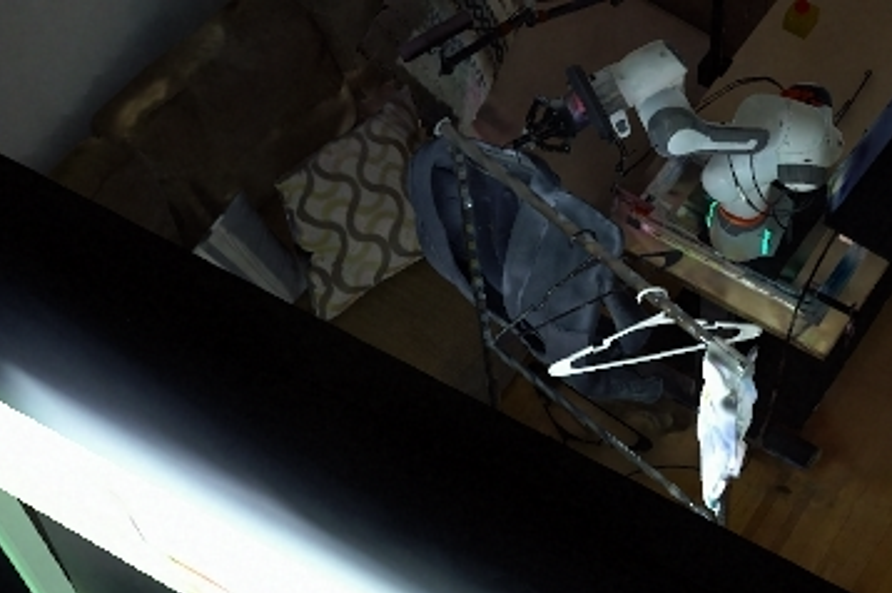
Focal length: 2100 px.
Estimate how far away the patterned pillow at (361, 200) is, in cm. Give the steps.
Real span ≈ 35.0 cm
Opposite edges: (324, 144), (405, 266)
Span in pixels = sqrt((405 - 324)^2 + (266 - 144)^2) = 146 px
Distance = focal length * real span / span in pixels = 2100 * 35.0 / 146 = 503.4 cm
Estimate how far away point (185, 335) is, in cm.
242.5
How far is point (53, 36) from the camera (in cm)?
478.8
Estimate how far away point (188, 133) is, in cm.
498.9
